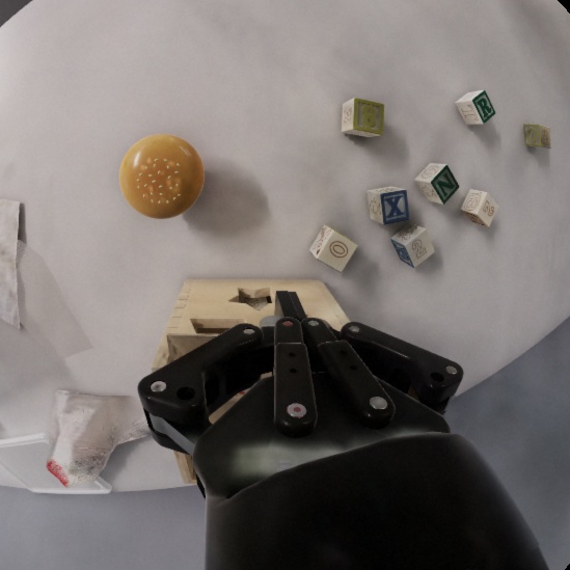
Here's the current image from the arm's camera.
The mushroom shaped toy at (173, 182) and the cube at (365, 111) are 17.2 cm apart.
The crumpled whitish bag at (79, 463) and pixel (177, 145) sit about 51.8 cm from each other.
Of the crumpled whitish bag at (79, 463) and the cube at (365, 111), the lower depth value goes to the cube.
